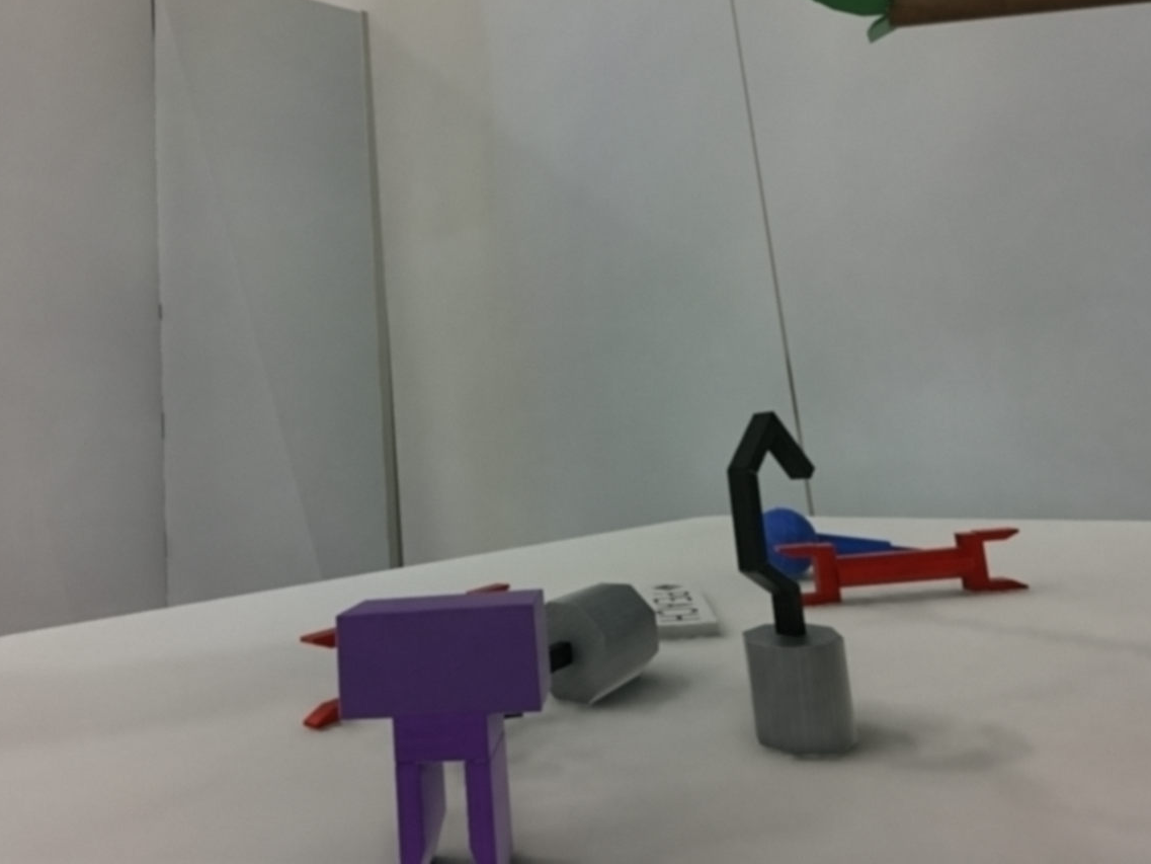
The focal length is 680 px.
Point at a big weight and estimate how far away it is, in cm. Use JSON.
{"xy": [596, 619], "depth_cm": 18.8}
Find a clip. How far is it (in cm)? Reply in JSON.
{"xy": [435, 673], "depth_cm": 11.1}
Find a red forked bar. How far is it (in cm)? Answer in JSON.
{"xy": [913, 565], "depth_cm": 27.5}
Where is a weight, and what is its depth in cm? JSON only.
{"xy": [816, 694], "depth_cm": 14.6}
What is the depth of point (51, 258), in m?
1.15
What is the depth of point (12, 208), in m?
1.12
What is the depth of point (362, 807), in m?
0.14
